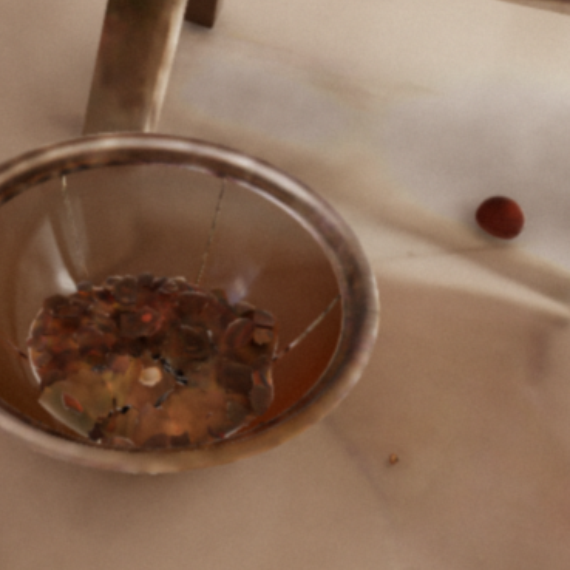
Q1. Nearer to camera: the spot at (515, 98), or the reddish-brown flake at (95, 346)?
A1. The reddish-brown flake at (95, 346)

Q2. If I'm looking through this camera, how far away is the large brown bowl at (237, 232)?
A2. Approx. 0.432 m

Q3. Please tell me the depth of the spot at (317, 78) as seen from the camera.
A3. Approx. 0.667 m

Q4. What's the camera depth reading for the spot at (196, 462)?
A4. Approx. 0.290 m

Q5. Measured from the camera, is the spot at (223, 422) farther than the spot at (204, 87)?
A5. No

